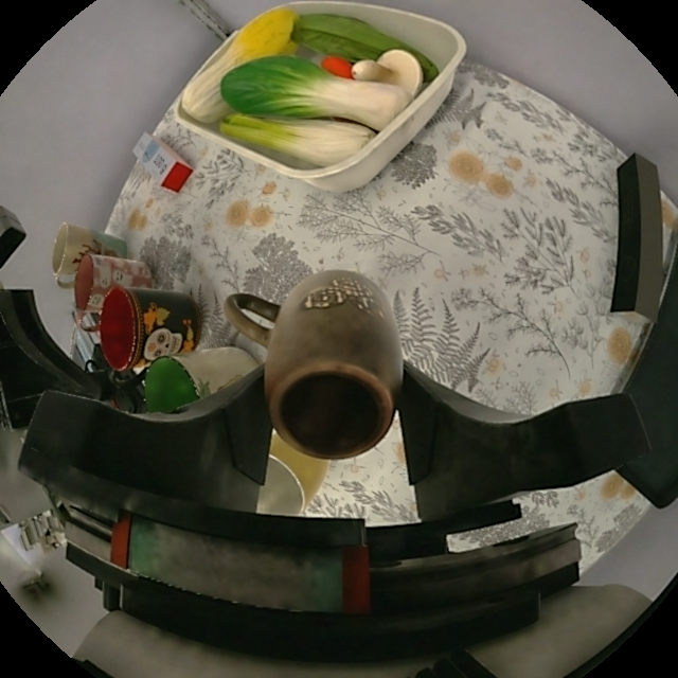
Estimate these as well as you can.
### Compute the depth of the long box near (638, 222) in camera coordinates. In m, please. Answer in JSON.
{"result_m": 0.158}

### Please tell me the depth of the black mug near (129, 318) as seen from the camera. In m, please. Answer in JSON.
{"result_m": 0.339}

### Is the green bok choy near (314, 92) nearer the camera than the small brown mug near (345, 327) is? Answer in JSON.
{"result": false}

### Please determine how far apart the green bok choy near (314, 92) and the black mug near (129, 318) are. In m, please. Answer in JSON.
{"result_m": 0.378}

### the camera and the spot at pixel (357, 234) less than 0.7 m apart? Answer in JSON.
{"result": true}

